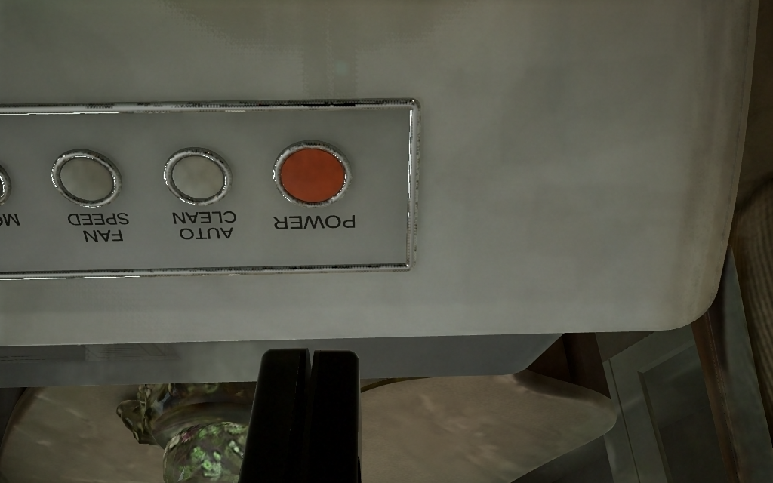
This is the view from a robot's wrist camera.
The sideways correction needed to align the end effector with point <279, 50> is 1.0 cm to the left.
Taken left-right from the claw, point <770, 128> is located 24.7 cm to the right.
The approach-axis offset between the TCP and point <279, 50> is 6.3 cm.
